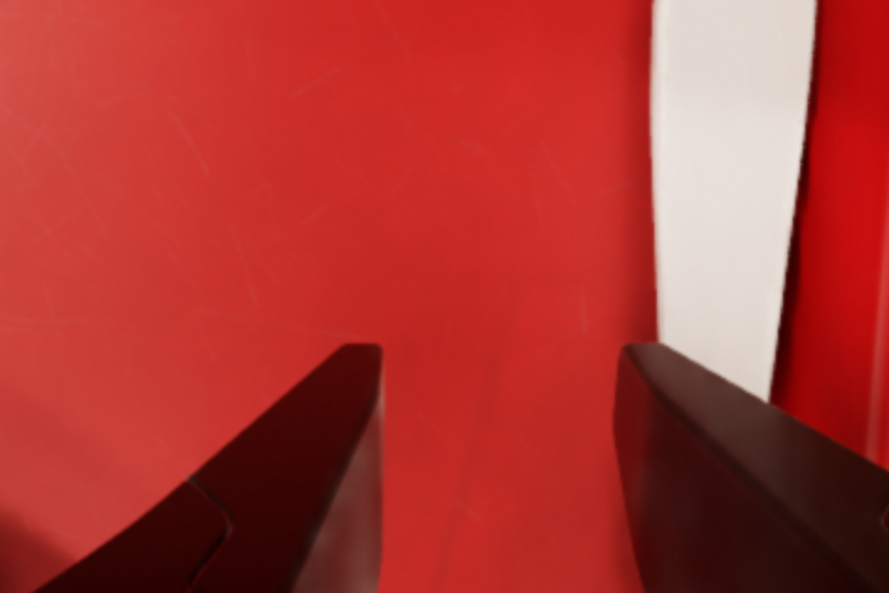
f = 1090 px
**Is the white plastic fork at x=707, y=164 positioned to the left or right of the gripper in this frame?**
right

**How far must I push the gripper forward so the fingertips line up with the white plastic fork at x=707, y=164?**
about 51 mm

**Measured only along the gripper's pointing direction, how far away from the fingertips is point x=114, y=295?**
about 53 mm

**need to line the fingers up with point x=114, y=295, which way, left or right?**
left

